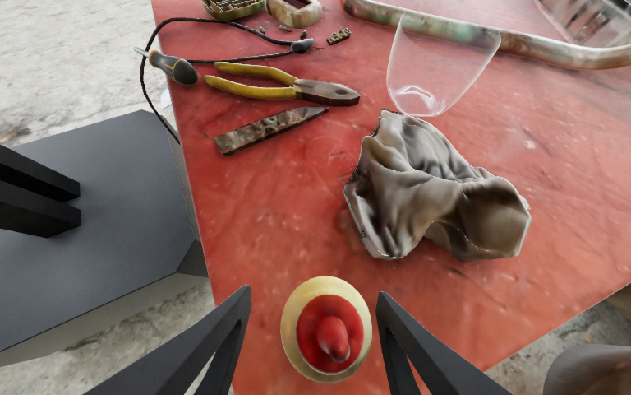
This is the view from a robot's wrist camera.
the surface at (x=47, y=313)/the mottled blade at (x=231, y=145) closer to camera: The mottled blade at (x=231, y=145)
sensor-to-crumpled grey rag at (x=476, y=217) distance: 14.5 centimeters
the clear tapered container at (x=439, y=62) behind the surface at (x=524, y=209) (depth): 4.4 centimeters
